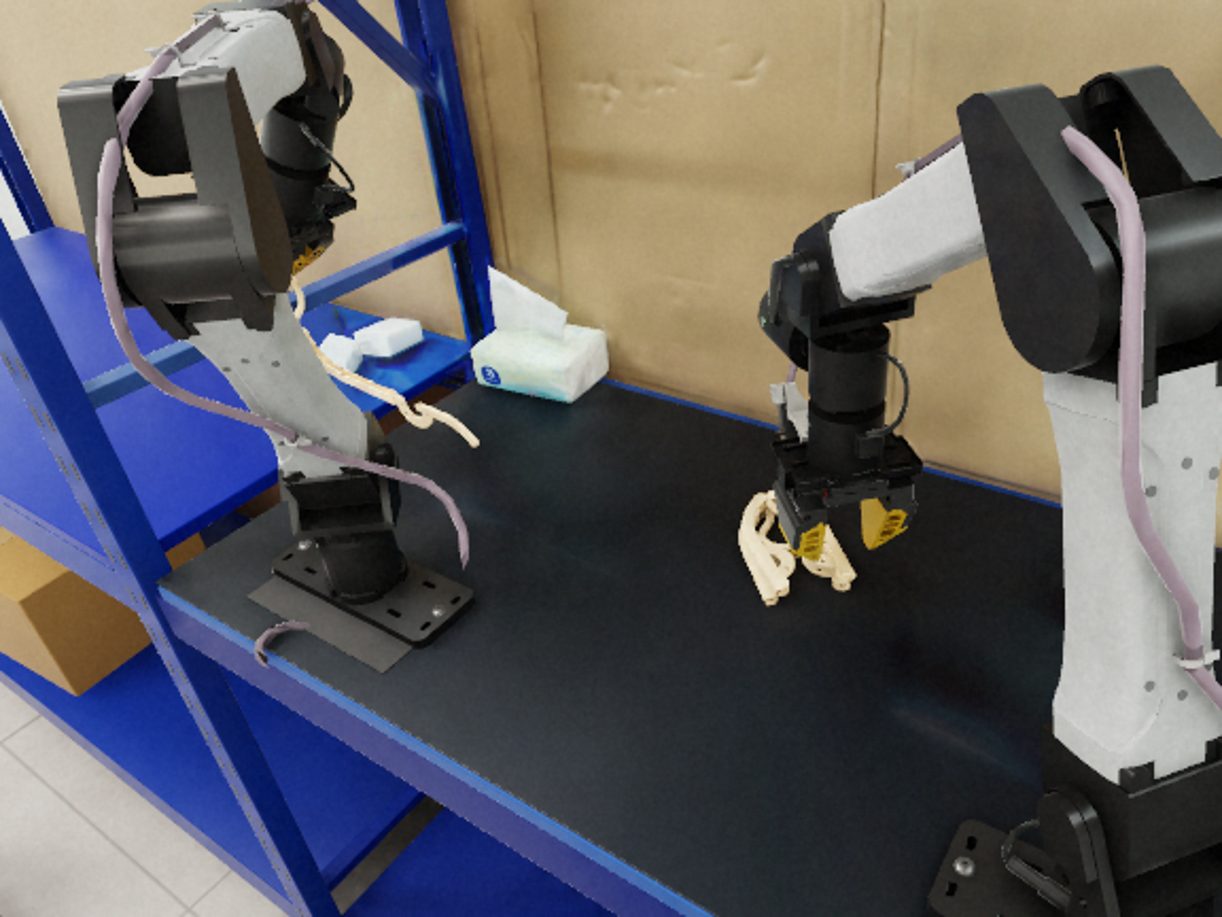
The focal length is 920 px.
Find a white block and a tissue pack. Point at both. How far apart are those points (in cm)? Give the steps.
White block: pixel (408, 332), depth: about 122.3 cm
Tissue pack: pixel (563, 366), depth: about 104.0 cm
Difference in the image plane: about 23.4 cm
Depth difference = 122.3 - 104.0 = 18.3 cm
Straight-line distance = sqrt(difference in the image plane^2 + depth difference^2) = sqrt(23.4^2 + 18.3^2) = 29.7 cm
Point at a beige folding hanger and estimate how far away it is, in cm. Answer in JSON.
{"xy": [756, 542], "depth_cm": 80.5}
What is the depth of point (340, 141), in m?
1.195
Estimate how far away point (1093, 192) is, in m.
0.362
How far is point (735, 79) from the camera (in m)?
0.877
